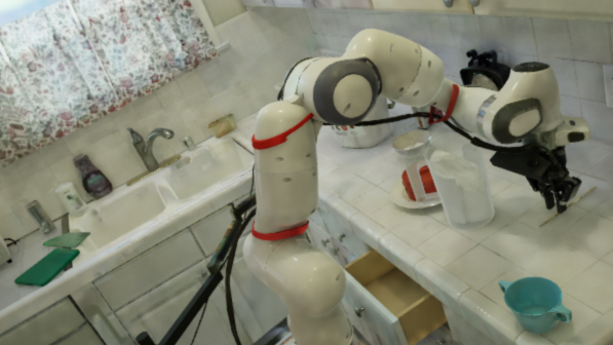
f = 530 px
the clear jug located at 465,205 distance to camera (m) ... 1.2
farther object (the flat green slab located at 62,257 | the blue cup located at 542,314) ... flat green slab
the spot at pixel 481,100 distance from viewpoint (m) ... 1.1
